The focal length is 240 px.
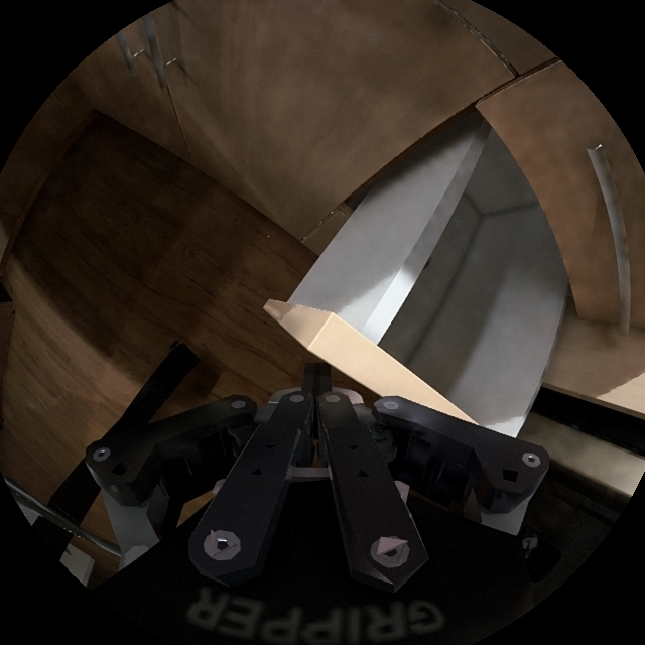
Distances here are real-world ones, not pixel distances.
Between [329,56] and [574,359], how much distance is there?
41.9 centimetres

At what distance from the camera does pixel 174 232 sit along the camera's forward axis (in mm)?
642

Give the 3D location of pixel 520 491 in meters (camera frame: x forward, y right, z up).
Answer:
(0.031, 0.042, -0.036)

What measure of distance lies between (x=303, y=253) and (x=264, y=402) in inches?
20.35

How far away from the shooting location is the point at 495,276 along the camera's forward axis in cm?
34.4

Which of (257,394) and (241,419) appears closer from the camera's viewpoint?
(241,419)

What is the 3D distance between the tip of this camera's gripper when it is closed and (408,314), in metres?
0.33

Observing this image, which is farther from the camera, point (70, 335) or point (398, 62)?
point (70, 335)

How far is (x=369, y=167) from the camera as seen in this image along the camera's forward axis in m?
0.26

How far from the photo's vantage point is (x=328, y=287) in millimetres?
216

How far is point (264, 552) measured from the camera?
0.03 metres

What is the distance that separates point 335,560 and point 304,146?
14.91 inches

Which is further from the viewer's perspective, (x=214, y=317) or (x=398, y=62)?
(x=214, y=317)

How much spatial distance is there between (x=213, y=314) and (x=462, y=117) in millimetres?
755

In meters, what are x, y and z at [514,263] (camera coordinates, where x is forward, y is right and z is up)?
(0.316, 0.324, 0.100)

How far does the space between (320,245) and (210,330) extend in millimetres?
426

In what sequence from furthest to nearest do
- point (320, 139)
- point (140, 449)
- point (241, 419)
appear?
point (320, 139), point (241, 419), point (140, 449)

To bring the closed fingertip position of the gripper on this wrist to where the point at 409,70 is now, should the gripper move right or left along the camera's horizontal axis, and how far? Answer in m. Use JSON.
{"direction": "right", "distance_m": 0.070}

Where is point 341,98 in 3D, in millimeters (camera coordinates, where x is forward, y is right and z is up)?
(171, 19, 224)

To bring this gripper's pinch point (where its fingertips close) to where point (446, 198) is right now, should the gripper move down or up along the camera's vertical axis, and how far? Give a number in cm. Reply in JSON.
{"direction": "up", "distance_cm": 10.9}

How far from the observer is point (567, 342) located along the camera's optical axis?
20.2 centimetres

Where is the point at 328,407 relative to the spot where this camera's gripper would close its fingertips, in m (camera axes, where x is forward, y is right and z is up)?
(-0.052, 0.004, 0.003)

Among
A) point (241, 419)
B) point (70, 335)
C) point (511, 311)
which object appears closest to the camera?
point (241, 419)

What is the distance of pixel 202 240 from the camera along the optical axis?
2.209 feet

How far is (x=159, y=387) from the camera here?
0.57 meters

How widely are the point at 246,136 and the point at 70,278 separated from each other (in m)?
0.81

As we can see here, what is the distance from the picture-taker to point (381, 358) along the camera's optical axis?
10.5cm
